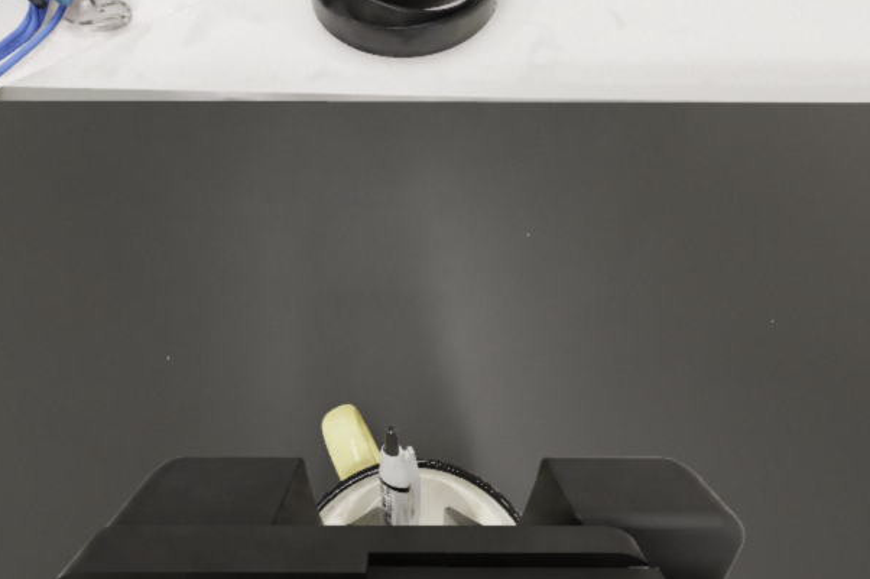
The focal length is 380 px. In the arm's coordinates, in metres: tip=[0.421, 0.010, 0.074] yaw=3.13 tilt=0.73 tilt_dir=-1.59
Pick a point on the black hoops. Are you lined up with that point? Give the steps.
Black hoops: pixel (367, 39)
Spot straight below the gripper: (411, 498)
Error right in the image: about -0.038 m
Error up in the image: about 0.387 m
Image right, in the arm's axes = (cos(yaw), sin(yaw)) = (cos(3.13), sin(3.13)) = (-1.000, 0.012)
Image up, in the arm's axes = (-sin(yaw), cos(yaw)) = (-0.012, -1.000)
Move = error right * image right + error up * image up = -0.038 * (-1.000, 0.012) + 0.387 * (-0.012, -1.000) = (0.033, -0.387) m
Goal = tip + move = (0.421, 0.010) + (0.033, -0.387) = (0.454, -0.377) m
Length of the move = sqrt(0.033^2 + (-0.387)^2) = 0.388 m
Lined up (within 0.02 m)? 0.388 >= 0.02, so no
